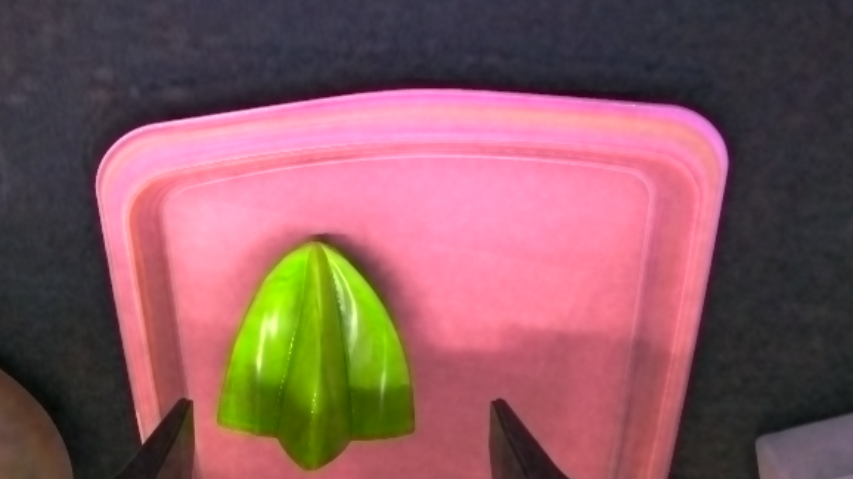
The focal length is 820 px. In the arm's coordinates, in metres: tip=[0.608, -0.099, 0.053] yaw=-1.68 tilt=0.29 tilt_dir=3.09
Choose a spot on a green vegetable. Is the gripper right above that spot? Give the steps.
Green vegetable: pixel (340, 347)
Spot straight below the gripper: (340, 356)
Offset right in the picture ≈ 0.000 m
Offset up in the picture ≈ 0.001 m
Picture right, in the arm's axes = (cos(yaw), sin(yaw)) = (cos(-1.68), sin(-1.68)) = (-0.109, -0.994)
Picture up, in the arm's axes = (-sin(yaw), cos(yaw)) = (0.994, -0.109)
Move = offset right · picture right + offset up · picture up = 0.000 · (-0.109, -0.994) + 0.001 · (0.994, -0.109) = (0.001, 0.000) m
New position = tip + move = (0.608, -0.099) + (0.001, 0.000) = (0.609, -0.099) m
Length of the move = √(0.001² + 0.000²) = 0.001 m
Lined up (within 0.02 m)? 0.001 < 0.02, so yes
